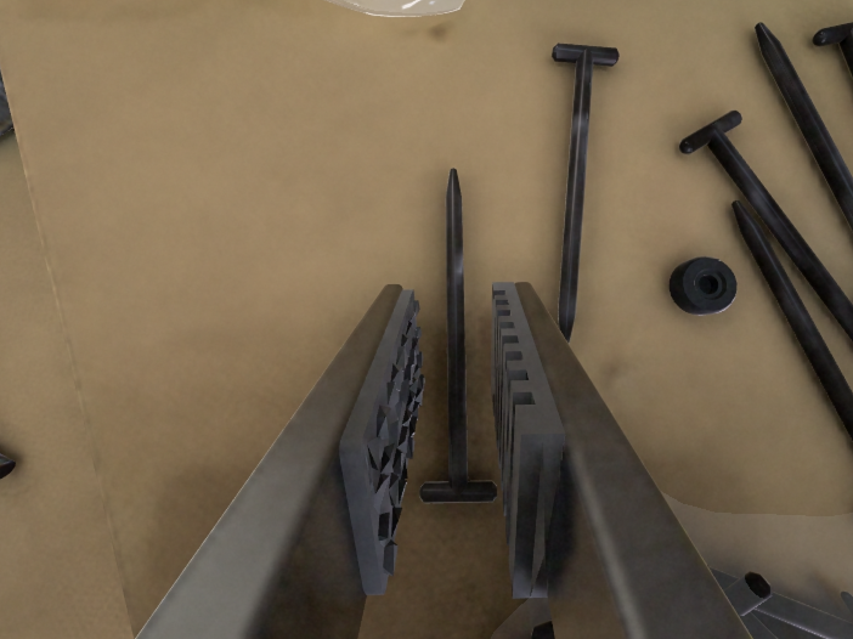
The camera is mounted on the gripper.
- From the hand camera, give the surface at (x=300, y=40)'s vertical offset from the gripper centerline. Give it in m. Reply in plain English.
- Around 0.065 metres up, I think.
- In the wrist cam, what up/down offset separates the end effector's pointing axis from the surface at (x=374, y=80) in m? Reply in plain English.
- You need 0.053 metres up.
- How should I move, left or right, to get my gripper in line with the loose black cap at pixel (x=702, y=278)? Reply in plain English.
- right
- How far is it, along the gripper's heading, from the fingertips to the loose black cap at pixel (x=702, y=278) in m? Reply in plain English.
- The loose black cap at pixel (x=702, y=278) is 0.029 metres ahead.
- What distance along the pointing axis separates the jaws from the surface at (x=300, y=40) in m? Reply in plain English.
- Something like 0.074 metres.
